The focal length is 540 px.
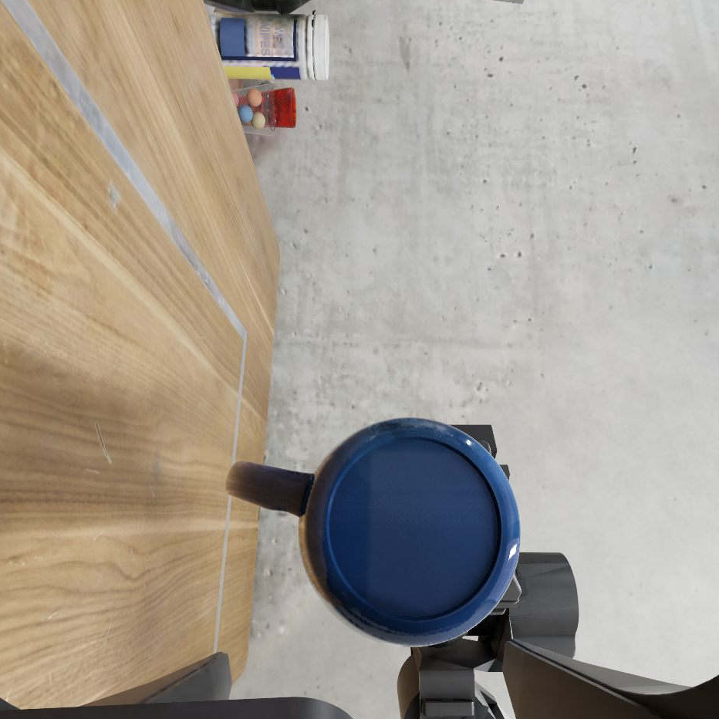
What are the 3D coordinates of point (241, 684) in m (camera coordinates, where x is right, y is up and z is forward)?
(-0.187, -0.513, 0.866)

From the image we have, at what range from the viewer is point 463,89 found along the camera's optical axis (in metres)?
1.225

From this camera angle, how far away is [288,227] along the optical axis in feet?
3.653

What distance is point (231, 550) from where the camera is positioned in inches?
29.53

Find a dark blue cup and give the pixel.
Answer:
(402, 552)

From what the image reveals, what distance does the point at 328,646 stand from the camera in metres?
0.882

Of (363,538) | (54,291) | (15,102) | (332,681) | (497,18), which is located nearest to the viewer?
(363,538)

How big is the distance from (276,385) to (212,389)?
1.247ft

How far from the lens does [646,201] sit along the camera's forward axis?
1.137 metres

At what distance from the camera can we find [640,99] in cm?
122.0

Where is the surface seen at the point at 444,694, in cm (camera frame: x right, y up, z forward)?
(5.4, -21.3, 34.6)

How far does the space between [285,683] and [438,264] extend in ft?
2.596

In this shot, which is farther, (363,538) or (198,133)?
(198,133)

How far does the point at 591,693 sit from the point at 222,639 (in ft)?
2.380

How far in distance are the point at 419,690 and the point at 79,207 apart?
0.375m

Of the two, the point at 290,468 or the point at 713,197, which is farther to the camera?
the point at 713,197

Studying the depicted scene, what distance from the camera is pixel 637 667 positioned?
87.2 centimetres

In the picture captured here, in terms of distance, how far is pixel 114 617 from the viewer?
1.318ft
